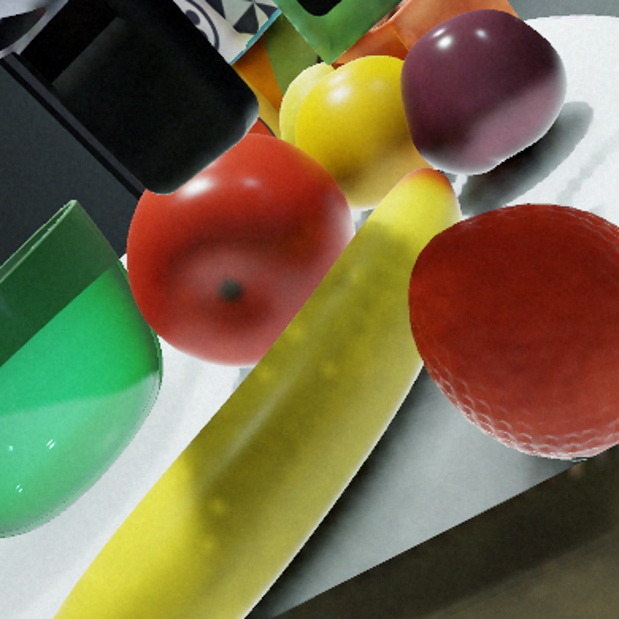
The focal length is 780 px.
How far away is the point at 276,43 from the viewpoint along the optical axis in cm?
41.8

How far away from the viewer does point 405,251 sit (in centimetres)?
19.6

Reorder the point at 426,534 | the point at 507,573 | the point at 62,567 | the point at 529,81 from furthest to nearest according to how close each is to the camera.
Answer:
the point at 62,567, the point at 529,81, the point at 426,534, the point at 507,573

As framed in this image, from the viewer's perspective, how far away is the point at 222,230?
233 millimetres

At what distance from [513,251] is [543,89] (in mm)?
133

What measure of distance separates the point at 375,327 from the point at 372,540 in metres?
0.05

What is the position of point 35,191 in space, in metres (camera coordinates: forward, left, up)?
(1.983, 0.674, 0.291)

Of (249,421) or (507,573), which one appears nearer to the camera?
(507,573)

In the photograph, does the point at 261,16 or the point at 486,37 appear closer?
the point at 486,37

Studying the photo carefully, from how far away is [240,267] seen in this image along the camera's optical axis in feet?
0.78

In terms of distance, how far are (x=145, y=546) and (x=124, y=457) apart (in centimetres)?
17.1

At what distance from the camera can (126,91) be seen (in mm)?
106

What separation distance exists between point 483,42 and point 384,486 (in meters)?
0.13

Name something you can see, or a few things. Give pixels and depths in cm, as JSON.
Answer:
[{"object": "dark purple plum", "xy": [486, 86], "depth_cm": 22.6}, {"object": "green bowl", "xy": [10, 392], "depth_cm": 27.5}, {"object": "red strawberry", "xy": [522, 332], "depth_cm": 11.3}]

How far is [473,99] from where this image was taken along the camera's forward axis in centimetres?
22.7

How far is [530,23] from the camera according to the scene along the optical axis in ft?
1.21

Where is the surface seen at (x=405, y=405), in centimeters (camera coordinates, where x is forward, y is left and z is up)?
(19.5, -2.4, -2.4)

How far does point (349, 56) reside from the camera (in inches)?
13.23
